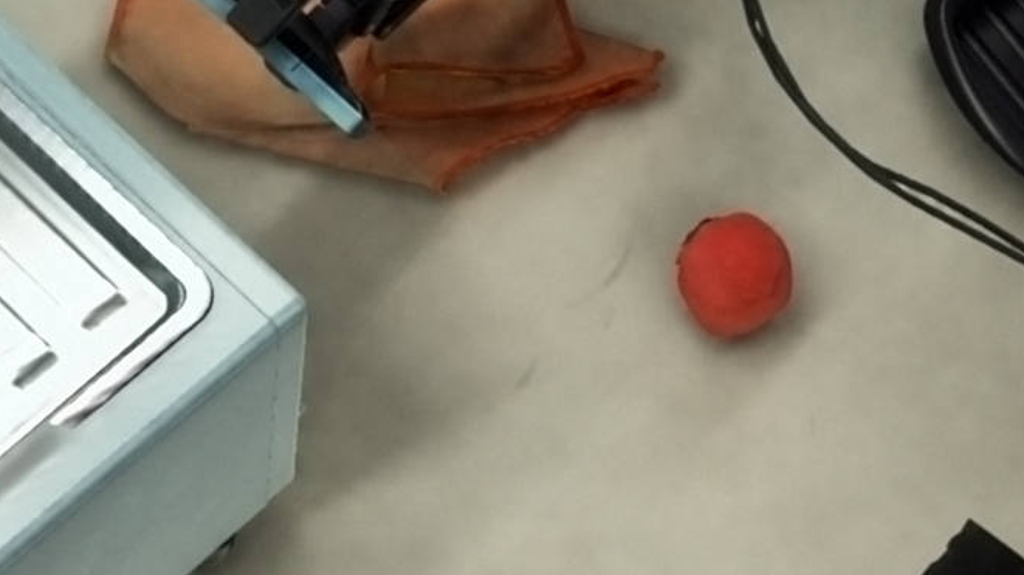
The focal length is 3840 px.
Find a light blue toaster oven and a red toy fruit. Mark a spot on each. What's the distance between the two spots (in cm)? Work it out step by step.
Light blue toaster oven: at (90, 11), depth ≈ 173.9 cm
Red toy fruit: at (719, 272), depth ≈ 174.0 cm
Difference in the image plane ≈ 30.9 cm
Depth difference = 174.0 − 173.9 = 0.1 cm
Distance = √(difference in the image plane² + depth difference²) = √(30.9² + 0.1²) = 30.9 cm
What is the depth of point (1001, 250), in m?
1.50
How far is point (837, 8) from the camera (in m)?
1.87
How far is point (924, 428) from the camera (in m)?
1.76
